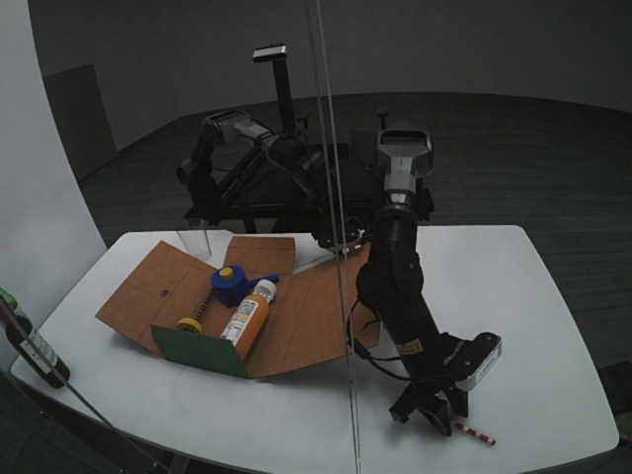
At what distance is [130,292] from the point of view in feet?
1.92

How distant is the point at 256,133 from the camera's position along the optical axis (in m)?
0.61

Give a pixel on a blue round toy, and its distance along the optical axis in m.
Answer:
[233,283], 0.618 m

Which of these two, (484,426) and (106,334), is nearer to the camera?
(484,426)

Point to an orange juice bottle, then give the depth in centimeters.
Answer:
(245, 326), 51.4 centimeters

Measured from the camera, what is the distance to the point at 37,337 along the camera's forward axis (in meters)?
0.42

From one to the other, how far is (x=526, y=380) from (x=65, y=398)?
2.661ft

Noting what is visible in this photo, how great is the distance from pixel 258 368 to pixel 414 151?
1.378 ft

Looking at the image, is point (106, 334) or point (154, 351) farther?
point (106, 334)

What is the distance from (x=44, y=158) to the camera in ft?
2.09

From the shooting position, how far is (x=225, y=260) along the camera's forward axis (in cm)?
73.9

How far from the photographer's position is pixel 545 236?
1848 mm

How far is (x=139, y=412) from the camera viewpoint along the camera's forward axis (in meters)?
0.43

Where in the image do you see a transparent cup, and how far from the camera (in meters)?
(198, 237), 0.728 meters

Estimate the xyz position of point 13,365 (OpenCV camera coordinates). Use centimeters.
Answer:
(-72.2, 30.7, 49.4)

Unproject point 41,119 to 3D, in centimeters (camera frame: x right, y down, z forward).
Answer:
(-72.8, -31.1, 61.0)

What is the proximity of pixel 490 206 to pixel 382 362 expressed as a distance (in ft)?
7.19

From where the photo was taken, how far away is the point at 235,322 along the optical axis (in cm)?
51.7

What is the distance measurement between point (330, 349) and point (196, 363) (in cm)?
24.0

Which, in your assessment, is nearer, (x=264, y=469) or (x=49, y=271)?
(x=264, y=469)
